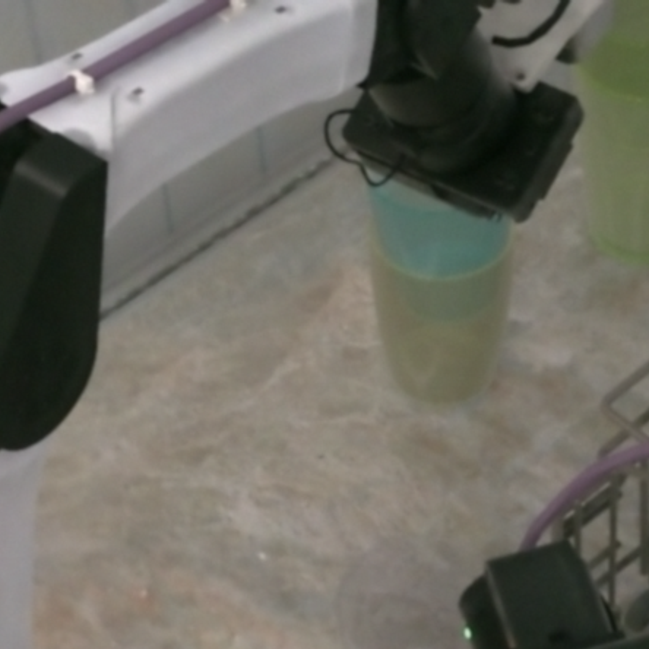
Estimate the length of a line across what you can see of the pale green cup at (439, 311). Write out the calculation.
Actual size ≈ 6.9 cm
Edge pixels: (376, 310), (508, 313)
Size in the image = √((508 − 376)² + (313 − 310)²) = 132 px
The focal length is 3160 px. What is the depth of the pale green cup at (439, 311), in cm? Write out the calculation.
Distance = focal length × actual size / size in the image = 3160 × 6.9 / 132 = 165.2 cm
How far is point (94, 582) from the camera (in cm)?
164.6
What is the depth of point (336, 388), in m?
1.709
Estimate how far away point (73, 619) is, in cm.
163.3
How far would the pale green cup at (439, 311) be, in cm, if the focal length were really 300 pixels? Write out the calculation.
Distance = focal length × actual size / size in the image = 300 × 6.9 / 132 = 15.7 cm
